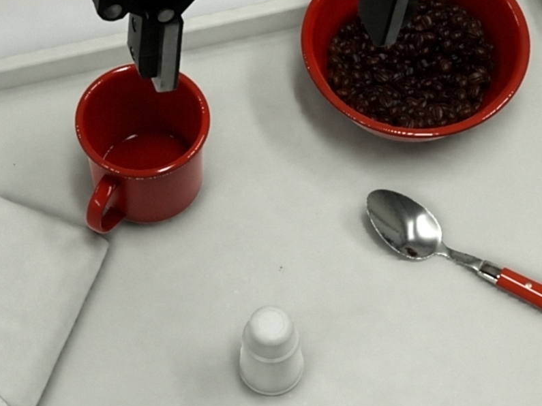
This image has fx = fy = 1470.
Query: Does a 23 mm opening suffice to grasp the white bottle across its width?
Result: No
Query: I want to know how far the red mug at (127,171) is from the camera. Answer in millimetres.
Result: ~979 mm
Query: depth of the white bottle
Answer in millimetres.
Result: ~949 mm
